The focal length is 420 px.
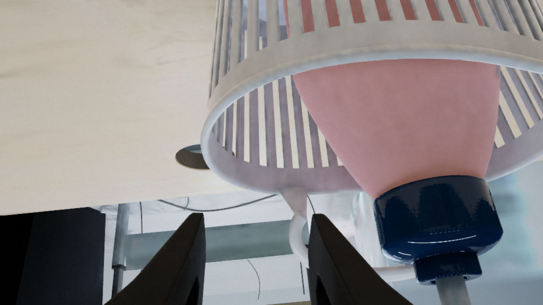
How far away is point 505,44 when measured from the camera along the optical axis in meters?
0.116

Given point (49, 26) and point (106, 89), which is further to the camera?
point (106, 89)

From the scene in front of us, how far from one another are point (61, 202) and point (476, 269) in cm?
40.5

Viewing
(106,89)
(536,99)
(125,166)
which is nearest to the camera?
(536,99)

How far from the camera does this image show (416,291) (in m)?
1.481

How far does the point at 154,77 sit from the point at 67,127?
0.293ft

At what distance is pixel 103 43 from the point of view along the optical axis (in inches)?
9.00

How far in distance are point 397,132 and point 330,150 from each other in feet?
0.224

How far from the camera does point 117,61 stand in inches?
9.56

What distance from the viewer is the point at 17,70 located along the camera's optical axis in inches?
9.55

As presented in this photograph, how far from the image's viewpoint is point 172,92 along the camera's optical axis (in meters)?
0.274

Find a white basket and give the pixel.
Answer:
(268, 65)

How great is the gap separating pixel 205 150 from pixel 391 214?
0.066 meters

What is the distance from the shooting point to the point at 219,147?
0.171 metres

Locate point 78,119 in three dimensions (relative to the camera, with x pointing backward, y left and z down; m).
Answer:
(-0.293, 0.134, -0.023)

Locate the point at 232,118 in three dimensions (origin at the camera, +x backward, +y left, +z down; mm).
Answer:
(-187, 17, -15)

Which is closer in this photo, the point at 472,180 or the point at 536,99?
the point at 472,180

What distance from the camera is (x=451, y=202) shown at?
4.82 inches
